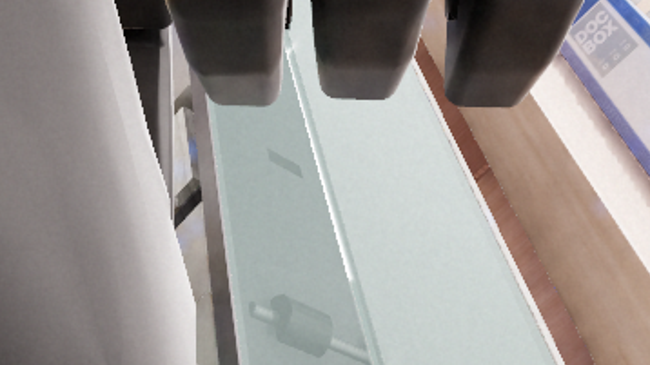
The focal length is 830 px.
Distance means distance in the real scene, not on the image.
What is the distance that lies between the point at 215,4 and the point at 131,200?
3.8cm

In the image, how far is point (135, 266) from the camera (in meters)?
0.06

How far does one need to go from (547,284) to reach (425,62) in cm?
22.6

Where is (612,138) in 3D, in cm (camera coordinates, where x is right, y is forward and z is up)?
(10.7, 30.7, 1.6)

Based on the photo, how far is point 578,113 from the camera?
0.961 feet

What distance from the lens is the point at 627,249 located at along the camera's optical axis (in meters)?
0.21

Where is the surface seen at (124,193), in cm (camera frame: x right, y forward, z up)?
(-1.4, 5.9, -0.1)

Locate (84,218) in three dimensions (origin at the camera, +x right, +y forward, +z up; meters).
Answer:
(-0.015, 0.052, -0.002)

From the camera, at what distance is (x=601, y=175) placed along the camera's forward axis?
0.804ft

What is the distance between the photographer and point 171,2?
0.09m

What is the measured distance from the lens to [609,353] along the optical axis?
0.664 ft

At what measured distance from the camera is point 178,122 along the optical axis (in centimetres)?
24.3

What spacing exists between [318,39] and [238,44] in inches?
0.49

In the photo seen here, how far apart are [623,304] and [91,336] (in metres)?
0.18

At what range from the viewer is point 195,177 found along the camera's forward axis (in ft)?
0.73

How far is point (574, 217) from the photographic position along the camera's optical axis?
8.90 inches
